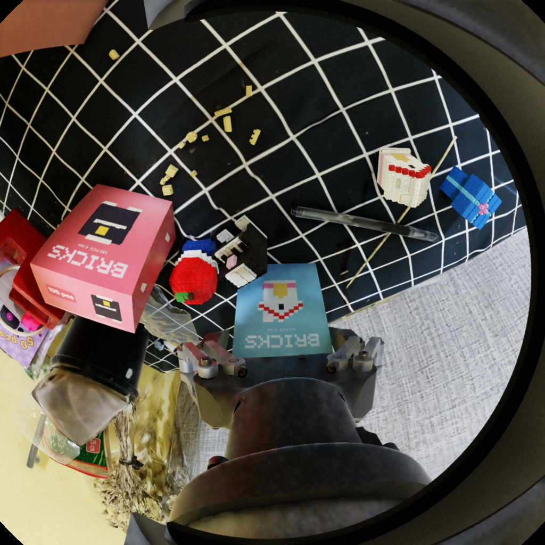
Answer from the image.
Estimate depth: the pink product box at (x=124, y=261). Its depth is about 0.141 meters.
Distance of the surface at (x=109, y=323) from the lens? It's about 0.147 meters away.
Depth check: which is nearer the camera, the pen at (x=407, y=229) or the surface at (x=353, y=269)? The pen at (x=407, y=229) sits closer.
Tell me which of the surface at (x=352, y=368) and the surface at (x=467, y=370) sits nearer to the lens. Going with the surface at (x=352, y=368).
